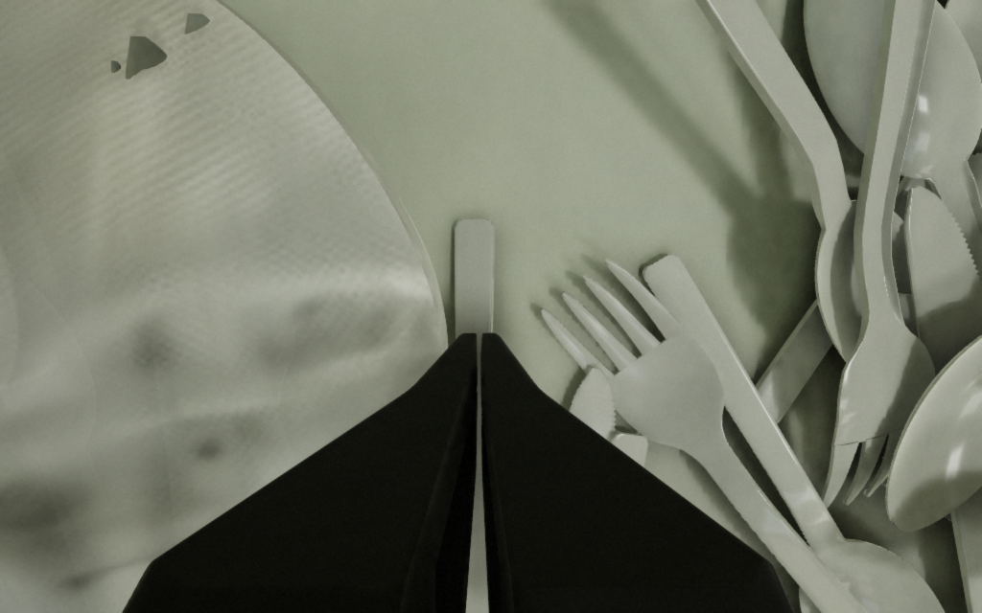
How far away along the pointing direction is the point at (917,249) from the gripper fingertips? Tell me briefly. Looks like 2.1 cm.
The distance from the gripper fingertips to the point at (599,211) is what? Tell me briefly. The point at (599,211) is 5.1 cm away.
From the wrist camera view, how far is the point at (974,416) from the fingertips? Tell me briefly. 11.3 cm in a straight line.
